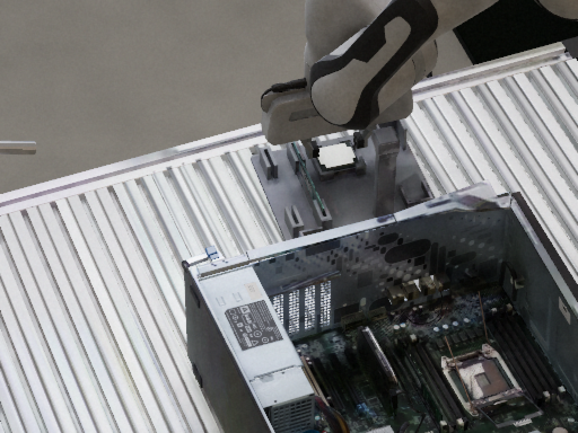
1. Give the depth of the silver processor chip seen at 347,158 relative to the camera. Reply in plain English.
Depth: 2.95 m.
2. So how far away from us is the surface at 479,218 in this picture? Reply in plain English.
Approximately 2.69 m.
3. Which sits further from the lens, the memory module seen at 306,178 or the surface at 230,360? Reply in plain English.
The memory module seen at 306,178, by depth.
